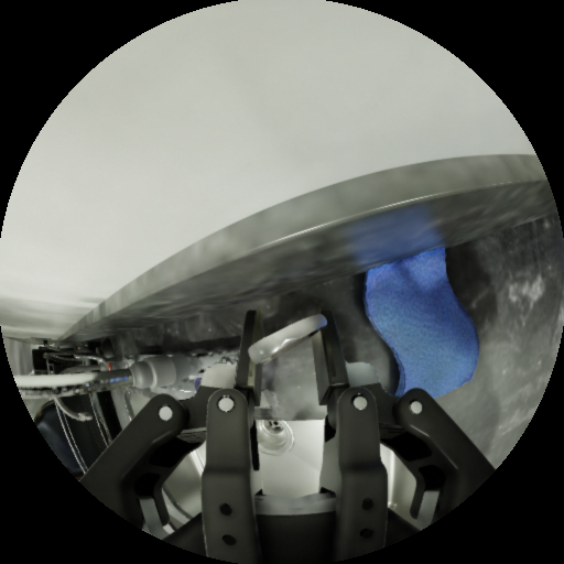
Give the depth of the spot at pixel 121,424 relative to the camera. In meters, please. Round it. Depth: 0.29 meters.
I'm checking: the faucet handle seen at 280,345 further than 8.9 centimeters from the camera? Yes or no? No
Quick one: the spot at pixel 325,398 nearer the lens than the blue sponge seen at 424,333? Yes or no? Yes
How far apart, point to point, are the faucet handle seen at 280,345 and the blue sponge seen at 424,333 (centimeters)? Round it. ~11 centimeters
